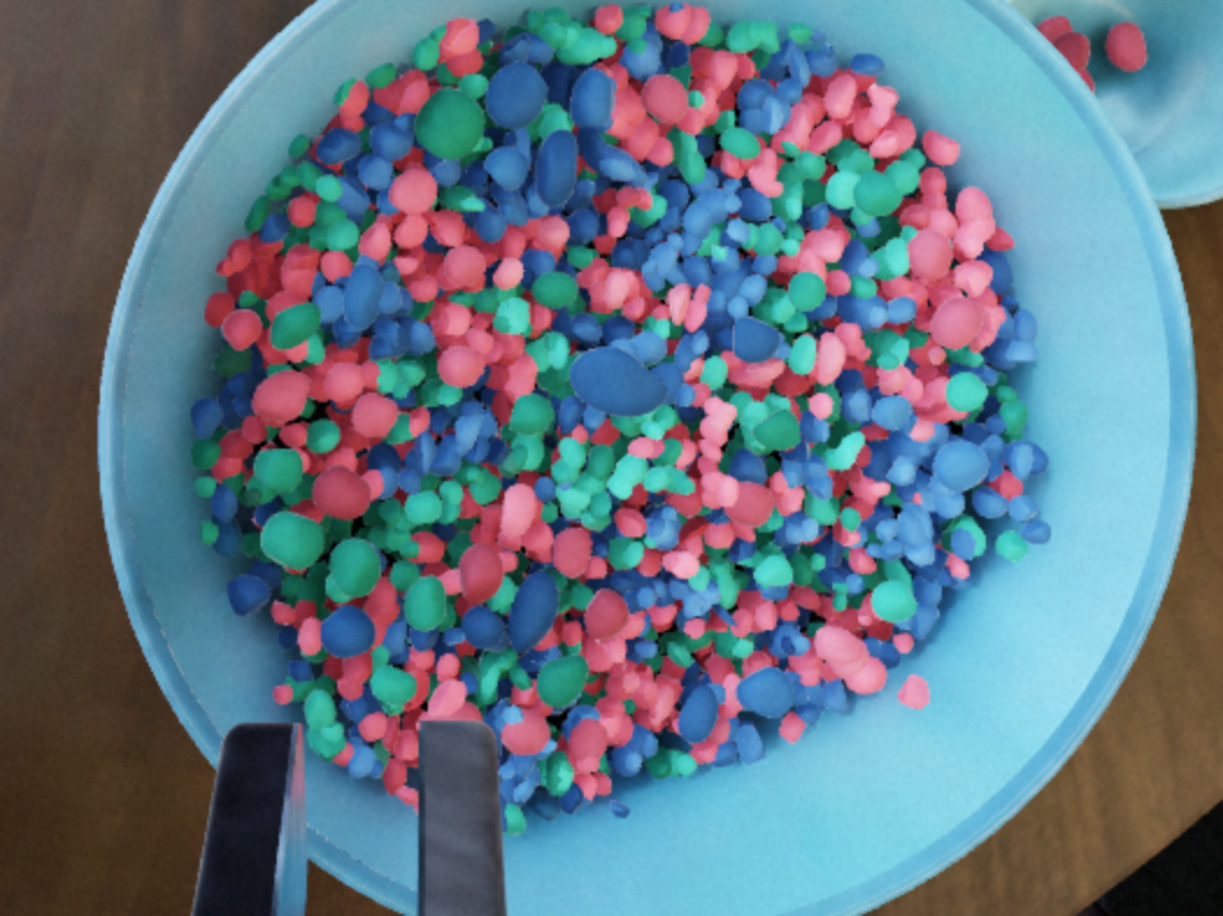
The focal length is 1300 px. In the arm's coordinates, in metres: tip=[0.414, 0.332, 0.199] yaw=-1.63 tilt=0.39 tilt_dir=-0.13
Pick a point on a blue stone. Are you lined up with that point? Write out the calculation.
Blue stone: at (559, 163)
Going straight down, the gripper lands at: (374, 477)
Gap right in the image: about 0.031 m
Gap up in the image: about 0.055 m
Image right, in the arm's axes = (cos(yaw), sin(yaw)) = (cos(-1.63), sin(-1.63)) = (-0.059, -0.998)
Image up, in the arm's axes = (-sin(yaw), cos(yaw)) = (0.998, -0.059)
Move = gap right * image right + gap up * image up = 0.031 * (-0.059, -0.998) + 0.055 * (0.998, -0.059) = (0.053, -0.034) m
New position = tip + move = (0.414, 0.332) + (0.053, -0.034) = (0.467, 0.298) m
Length of the move = sqrt(0.053^2 + (-0.034)^2) = 0.063 m
Lined up (within 0.02 m)? 0.063 >= 0.02, so no
